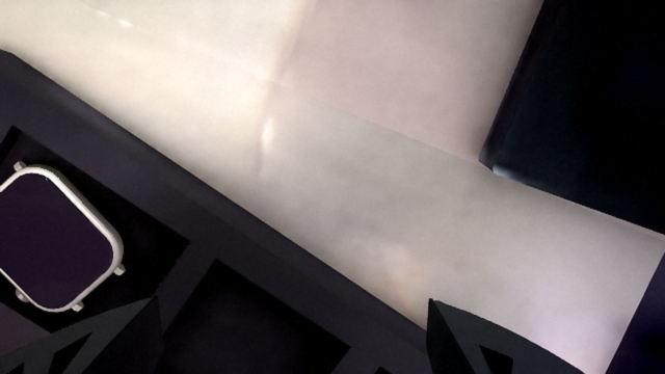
the watch at (71, 255) to the spot at pixel (586, 106) straight line - 180 mm
distance from the spot at pixel (133, 123) to the spot at pixel (658, 34) - 183 mm
distance from camera to the watch at (71, 255) - 239 mm
the spot at pixel (416, 308) z-depth - 273 mm
the spot at pixel (658, 34) distance from lens - 248 mm
range to the spot at pixel (348, 87) - 257 mm
depth of the spot at pixel (193, 166) - 261 mm
sensor-to-spot at pixel (586, 106) distance - 252 mm
